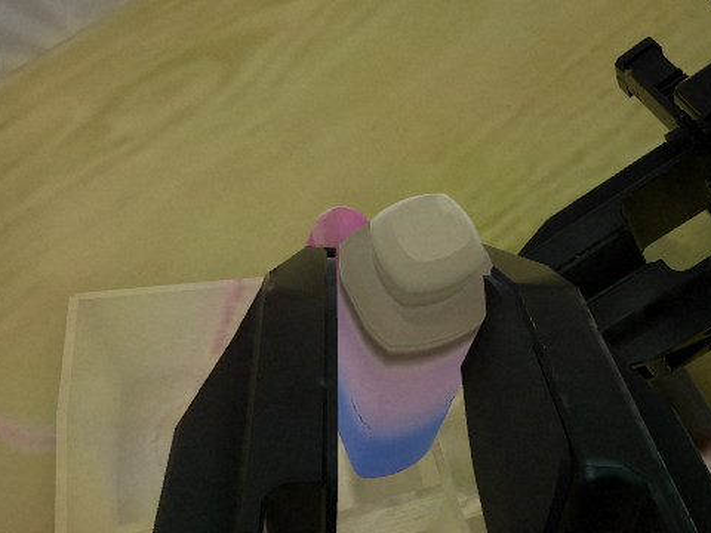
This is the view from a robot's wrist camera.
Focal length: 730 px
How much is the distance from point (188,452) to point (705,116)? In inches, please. 4.8 inches
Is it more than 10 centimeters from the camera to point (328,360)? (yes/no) No
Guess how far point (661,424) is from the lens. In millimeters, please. 73 millimeters
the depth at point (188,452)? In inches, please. 2.7 inches
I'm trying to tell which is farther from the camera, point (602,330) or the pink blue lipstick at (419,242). Point (602,330)
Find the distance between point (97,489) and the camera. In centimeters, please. 16.3 centimeters
